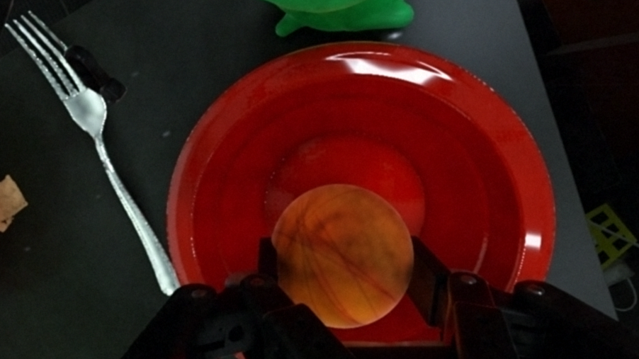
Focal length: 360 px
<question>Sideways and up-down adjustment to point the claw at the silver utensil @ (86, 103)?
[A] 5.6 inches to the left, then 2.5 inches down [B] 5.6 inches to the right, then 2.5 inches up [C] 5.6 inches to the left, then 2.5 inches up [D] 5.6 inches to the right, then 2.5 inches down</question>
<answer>C</answer>
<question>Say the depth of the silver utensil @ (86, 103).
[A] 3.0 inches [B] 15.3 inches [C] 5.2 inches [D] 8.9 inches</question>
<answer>D</answer>
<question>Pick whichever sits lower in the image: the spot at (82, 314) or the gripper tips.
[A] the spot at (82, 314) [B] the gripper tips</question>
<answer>A</answer>
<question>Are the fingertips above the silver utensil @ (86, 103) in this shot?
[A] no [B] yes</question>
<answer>A</answer>
